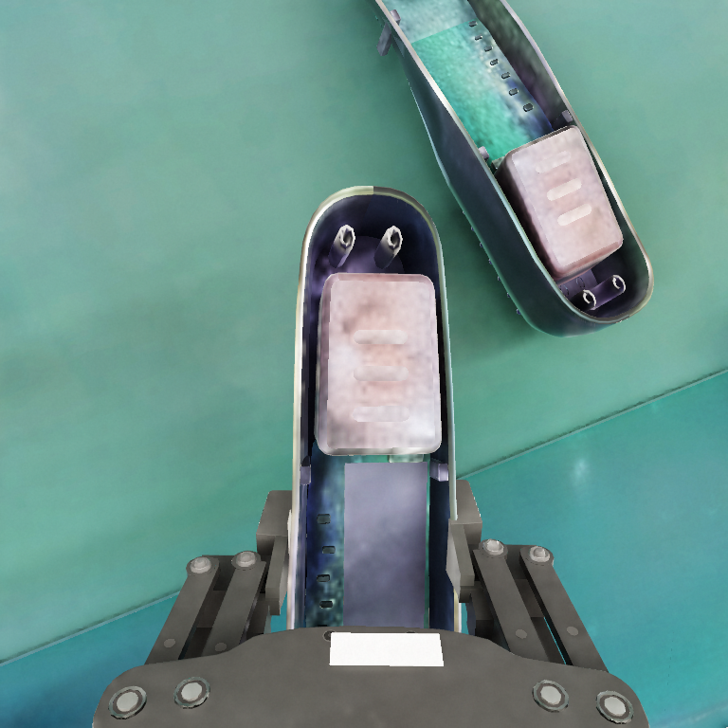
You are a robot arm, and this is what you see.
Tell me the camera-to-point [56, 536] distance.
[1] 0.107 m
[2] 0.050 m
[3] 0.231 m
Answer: [3] 0.231 m
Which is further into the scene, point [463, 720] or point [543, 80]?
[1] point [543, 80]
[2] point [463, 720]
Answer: [1] point [543, 80]
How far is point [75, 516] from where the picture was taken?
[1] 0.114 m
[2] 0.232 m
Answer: [2] 0.232 m
